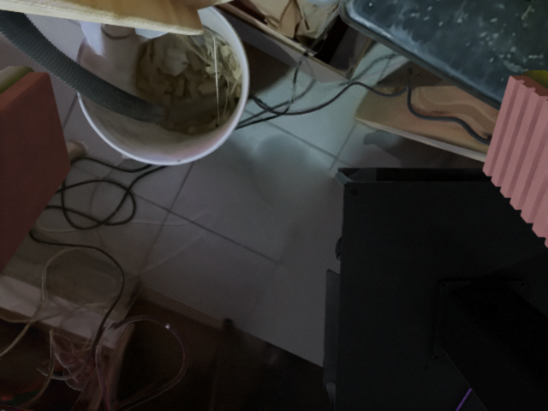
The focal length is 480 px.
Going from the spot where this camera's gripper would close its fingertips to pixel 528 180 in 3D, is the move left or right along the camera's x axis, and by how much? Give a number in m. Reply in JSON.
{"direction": "right", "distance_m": 0.042}

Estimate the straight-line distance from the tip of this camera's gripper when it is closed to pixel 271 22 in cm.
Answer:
74.7

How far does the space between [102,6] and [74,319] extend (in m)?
0.993

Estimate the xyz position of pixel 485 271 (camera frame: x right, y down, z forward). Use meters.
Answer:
(0.422, 0.133, 0.957)

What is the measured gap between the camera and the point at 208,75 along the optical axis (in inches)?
43.82

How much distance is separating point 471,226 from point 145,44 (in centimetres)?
80.4

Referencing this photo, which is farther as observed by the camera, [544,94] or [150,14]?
[150,14]

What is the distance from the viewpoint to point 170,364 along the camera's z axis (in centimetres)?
102.9

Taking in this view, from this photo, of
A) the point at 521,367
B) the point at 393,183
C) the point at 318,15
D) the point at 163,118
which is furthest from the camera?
the point at 163,118

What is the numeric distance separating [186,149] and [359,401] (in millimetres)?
641

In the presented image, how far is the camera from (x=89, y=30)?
0.755m

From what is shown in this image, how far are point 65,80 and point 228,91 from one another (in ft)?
1.405

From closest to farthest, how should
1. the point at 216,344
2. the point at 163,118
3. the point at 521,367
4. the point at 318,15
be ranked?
the point at 521,367
the point at 318,15
the point at 163,118
the point at 216,344

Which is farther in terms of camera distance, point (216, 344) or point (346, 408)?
point (216, 344)

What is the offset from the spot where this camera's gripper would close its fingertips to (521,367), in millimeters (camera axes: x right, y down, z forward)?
(358, 258, 591)

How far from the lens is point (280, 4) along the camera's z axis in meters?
0.788

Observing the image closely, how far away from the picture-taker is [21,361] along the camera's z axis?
1.002 m

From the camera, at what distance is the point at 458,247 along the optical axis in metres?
0.943

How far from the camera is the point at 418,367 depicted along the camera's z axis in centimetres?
100.3

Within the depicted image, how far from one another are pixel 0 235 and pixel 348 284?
3.012ft

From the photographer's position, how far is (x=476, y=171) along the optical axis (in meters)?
1.081

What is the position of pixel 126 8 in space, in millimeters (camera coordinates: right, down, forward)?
(-63, -85, 205)

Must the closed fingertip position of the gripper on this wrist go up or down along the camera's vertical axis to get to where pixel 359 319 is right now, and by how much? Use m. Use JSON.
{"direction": "down", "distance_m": 0.255}

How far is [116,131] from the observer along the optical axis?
2.901ft

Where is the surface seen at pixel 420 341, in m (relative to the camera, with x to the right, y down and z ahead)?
(0.303, 0.280, 0.988)

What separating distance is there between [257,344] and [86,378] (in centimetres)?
46.1

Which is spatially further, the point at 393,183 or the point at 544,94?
the point at 393,183
